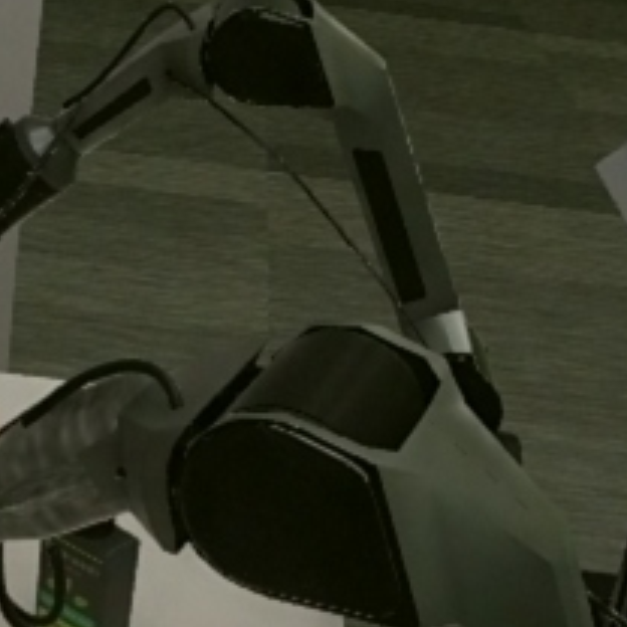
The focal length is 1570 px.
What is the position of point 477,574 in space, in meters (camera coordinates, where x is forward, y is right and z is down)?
(0.488, 0.051, 0.081)

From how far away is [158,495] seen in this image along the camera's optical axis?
495 millimetres

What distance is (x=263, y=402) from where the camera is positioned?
0.483 m

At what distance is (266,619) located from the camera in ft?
3.804

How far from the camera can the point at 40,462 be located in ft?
1.733

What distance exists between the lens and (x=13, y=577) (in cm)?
115.8

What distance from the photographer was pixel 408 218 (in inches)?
41.71

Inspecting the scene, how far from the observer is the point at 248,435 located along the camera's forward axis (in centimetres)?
46.9

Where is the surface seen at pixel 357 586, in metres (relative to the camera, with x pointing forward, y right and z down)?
(0.477, 0.013, 0.083)

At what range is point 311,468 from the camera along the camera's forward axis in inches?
18.31

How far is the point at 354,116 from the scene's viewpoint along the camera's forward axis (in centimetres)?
102.8

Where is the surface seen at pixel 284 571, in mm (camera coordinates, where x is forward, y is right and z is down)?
(482, -9, 80)
